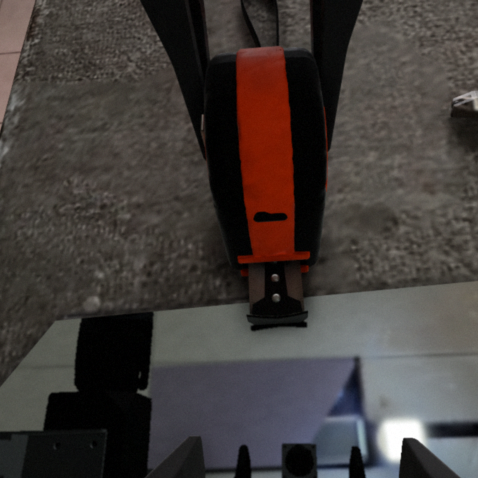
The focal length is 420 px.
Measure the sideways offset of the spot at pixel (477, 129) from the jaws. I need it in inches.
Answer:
For the spot at pixel (477, 129): 3.4 in to the right.
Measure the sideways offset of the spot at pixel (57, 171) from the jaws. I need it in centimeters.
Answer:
Estimate: 11.9 cm to the left.
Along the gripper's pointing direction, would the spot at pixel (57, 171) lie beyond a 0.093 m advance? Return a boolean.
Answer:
true
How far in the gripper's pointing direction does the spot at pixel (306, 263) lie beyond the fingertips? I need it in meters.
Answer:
0.080 m from the fingertips.
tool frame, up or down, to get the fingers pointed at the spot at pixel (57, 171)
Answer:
In the tool frame, pointing straight at the spot at pixel (57, 171) requires the gripper to move up.
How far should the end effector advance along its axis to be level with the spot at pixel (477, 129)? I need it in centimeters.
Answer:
I'd say 13.8 cm.
